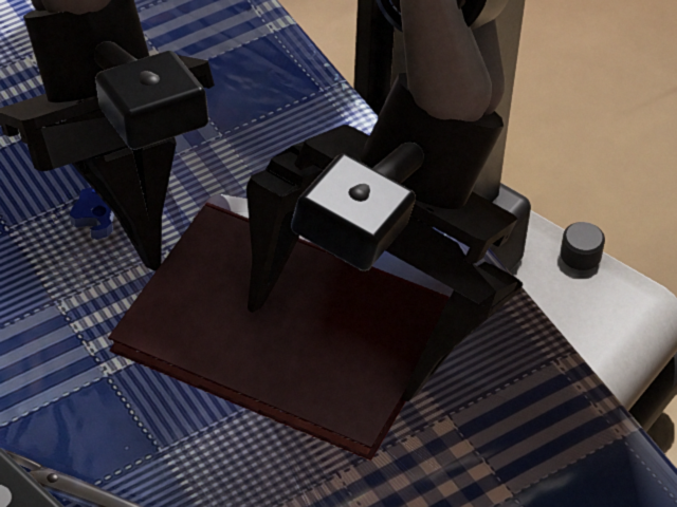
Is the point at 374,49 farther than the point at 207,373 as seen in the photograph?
Yes

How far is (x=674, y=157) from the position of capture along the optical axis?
2.26 metres

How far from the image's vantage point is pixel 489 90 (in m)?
0.95

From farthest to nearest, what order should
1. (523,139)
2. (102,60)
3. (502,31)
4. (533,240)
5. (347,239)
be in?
(523,139) → (533,240) → (502,31) → (102,60) → (347,239)

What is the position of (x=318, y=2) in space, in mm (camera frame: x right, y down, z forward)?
(-23, -300, 2402)

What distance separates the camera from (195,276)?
1.05 m

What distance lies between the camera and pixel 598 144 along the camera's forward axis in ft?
7.45

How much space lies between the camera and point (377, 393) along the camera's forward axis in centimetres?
100.6

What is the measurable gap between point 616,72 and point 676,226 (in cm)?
23.7

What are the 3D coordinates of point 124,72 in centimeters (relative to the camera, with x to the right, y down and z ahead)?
(-10.2, -8.7, 95.8)

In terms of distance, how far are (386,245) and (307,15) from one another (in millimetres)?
1511

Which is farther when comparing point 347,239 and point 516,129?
point 516,129

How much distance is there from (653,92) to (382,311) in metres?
1.35

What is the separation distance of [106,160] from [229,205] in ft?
0.70

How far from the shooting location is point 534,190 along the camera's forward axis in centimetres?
222.6

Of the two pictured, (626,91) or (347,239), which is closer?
(347,239)

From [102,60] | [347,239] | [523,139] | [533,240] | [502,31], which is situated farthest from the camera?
[523,139]

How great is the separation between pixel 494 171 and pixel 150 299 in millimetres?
807

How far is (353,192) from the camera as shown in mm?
899

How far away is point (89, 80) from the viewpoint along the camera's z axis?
1010mm

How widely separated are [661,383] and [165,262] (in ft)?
3.20

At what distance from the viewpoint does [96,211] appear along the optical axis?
48.48 inches

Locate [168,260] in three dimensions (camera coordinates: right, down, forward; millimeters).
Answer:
(-90, 4, 1060)
